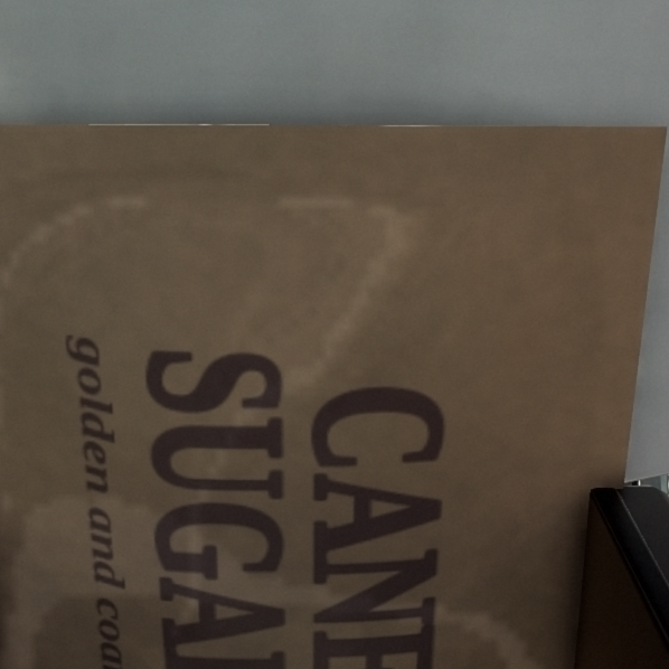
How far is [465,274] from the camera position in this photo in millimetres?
68

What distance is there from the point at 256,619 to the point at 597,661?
0.025 meters

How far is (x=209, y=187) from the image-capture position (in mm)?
66

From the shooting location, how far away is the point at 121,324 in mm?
68

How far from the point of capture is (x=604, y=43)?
112 mm

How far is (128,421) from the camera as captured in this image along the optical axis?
0.070 metres

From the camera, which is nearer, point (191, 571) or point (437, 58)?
point (191, 571)

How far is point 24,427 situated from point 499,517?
0.035 m

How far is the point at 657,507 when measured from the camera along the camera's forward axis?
2.85 inches

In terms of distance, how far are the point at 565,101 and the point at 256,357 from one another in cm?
6.2

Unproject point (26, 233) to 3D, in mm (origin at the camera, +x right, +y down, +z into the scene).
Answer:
(-20, -7, 67)

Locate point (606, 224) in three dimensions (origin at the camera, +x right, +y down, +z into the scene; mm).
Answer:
(18, -7, 68)

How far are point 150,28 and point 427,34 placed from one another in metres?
0.030

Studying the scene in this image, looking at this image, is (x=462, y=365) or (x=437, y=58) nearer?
(x=462, y=365)

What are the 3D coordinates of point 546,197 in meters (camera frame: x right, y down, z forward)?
(0.014, -0.009, 0.067)

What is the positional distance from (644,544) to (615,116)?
0.062 meters

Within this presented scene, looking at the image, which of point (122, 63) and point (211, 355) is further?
point (122, 63)

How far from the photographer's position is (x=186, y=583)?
2.91 inches

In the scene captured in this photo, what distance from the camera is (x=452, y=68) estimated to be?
111 mm

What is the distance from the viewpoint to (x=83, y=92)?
10.8 centimetres

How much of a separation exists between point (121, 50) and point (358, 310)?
5.4 centimetres
